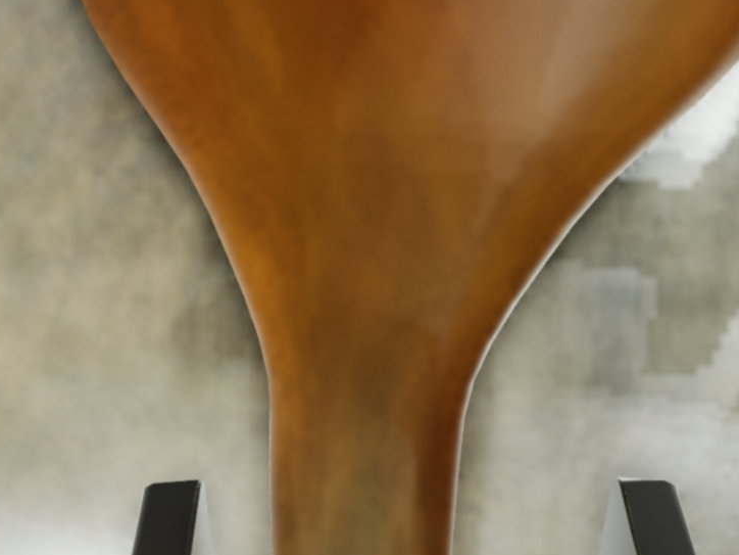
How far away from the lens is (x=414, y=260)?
0.391 ft

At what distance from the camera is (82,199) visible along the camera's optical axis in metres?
0.13

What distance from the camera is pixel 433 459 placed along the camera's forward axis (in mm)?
132

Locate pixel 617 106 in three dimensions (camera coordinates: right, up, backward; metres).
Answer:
(0.024, 0.017, -0.111)

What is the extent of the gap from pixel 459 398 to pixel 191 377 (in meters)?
0.04

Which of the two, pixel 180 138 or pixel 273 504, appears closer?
pixel 180 138

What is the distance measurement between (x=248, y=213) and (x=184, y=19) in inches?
0.85

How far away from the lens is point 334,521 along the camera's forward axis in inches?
5.27

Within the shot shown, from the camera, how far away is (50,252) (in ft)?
0.43

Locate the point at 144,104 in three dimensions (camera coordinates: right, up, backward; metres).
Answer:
(-0.022, 0.017, -0.109)

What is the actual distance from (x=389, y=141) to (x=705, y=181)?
0.04m

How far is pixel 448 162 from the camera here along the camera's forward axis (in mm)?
113

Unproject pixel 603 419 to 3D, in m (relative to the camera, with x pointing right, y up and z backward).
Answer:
(0.030, -0.018, -0.146)

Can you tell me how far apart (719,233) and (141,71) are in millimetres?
67

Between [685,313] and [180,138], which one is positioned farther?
[685,313]

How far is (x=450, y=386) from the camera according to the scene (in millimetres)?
128

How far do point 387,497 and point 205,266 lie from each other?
3.4 cm

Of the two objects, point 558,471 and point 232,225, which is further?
point 558,471

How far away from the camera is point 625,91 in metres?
0.11

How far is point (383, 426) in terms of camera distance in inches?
5.07

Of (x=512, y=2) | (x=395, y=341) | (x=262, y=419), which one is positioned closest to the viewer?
(x=512, y=2)

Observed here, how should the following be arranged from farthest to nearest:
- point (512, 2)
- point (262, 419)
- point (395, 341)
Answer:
point (262, 419)
point (395, 341)
point (512, 2)

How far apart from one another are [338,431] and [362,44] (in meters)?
0.05
